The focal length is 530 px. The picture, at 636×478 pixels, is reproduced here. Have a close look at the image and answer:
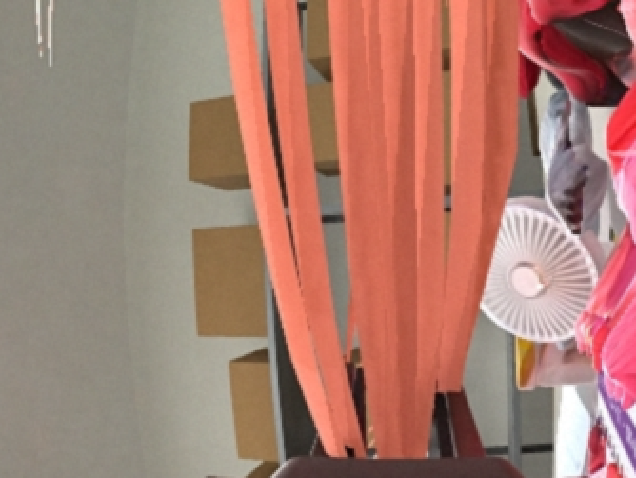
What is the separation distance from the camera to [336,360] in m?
0.084

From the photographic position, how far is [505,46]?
0.279ft

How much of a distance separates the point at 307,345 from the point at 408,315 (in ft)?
0.068

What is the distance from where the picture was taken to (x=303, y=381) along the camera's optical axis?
0.084m

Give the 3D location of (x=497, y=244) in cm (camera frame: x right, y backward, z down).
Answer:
(14.1, -39.6, 0.5)

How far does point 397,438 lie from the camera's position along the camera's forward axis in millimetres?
98

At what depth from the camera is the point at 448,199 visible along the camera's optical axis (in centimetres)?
198.7

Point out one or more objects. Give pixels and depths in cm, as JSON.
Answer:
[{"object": "large orange thread skein", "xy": [402, 263], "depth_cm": 8.2}]

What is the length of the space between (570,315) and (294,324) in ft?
1.180

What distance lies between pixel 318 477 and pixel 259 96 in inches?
1.52

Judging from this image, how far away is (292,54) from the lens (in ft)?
0.188

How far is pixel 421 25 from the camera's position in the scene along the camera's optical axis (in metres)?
0.069

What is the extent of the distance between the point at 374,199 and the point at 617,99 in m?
0.412

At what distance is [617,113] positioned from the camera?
0.264 metres

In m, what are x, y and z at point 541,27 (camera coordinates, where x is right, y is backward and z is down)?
(0.155, -0.328, -0.151)
